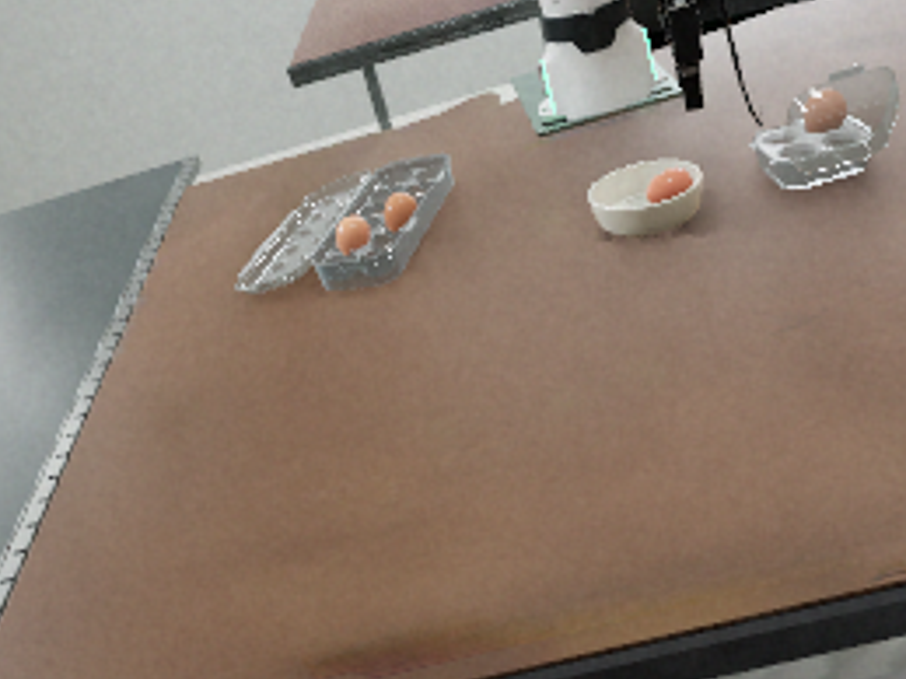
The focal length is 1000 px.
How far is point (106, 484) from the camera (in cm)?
94.2
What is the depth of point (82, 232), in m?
1.632
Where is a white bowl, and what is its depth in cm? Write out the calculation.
Position in the image: (631, 215)
Edge pixels: (591, 207), (699, 189)
Size in the image = √((699 − 591)² + (207 − 189)²) = 109 px
True size ≈ 11.0 cm
Depth = focal length × true size / size in the image = 1000 × 11.0 / 109 = 100.9 cm
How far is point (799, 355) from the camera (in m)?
0.805
